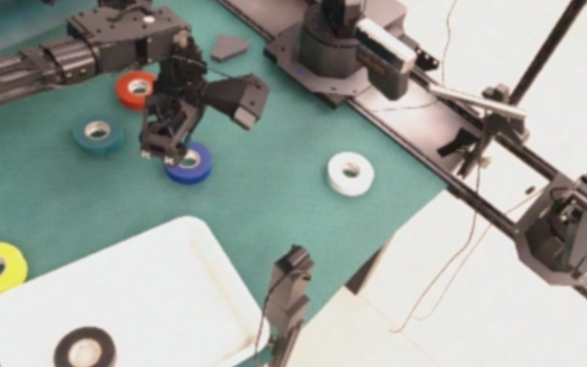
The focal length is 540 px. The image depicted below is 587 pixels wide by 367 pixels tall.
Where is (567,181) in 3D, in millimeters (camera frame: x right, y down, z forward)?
(497, -4, 954)

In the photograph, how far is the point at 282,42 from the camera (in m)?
1.045

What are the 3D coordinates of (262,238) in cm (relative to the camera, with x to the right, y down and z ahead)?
(-4.7, 8.5, 82.8)

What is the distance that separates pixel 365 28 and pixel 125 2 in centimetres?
36.0

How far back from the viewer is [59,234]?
0.790 metres

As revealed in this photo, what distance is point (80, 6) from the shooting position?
1043mm

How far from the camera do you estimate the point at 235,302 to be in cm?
74.0

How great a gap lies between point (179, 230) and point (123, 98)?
281mm

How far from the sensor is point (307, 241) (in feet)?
2.742

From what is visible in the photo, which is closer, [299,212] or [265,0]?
[299,212]

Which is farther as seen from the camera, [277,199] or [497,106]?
[277,199]

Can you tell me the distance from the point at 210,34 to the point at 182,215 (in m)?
0.418

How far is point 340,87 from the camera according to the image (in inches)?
39.22

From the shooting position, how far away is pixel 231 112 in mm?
686

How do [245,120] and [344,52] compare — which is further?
[344,52]

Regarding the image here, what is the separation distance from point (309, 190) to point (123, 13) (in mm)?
407

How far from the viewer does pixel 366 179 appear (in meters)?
0.899
